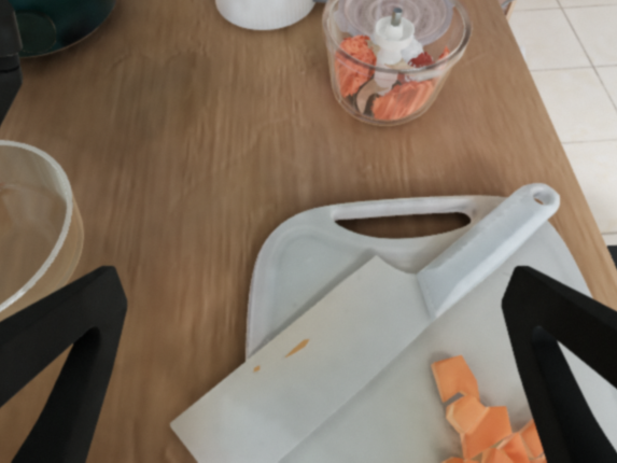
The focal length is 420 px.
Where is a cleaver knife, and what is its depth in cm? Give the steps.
Location: (264, 407)
Edge pixels: (341, 283), (398, 353)
Size in the image = √((398 - 341)² + (353 - 283)²) = 90 px
True size ≈ 5.0 cm
Distance = focal length · true size / size in the image = 420 · 5.0 / 90 = 23.3 cm
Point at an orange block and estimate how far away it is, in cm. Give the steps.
Location: (445, 375)
Edge pixels: (438, 388), (474, 376)
Size in the image = √((474 - 438)² + (388 - 376)²) = 38 px
True size ≈ 2.0 cm
Distance = focal length · true size / size in the image = 420 · 2.0 / 38 = 22.1 cm
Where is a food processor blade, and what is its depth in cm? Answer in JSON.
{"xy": [393, 37], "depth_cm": 29.3}
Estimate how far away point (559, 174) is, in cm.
30.8
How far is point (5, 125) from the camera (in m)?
0.341
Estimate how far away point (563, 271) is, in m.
0.254
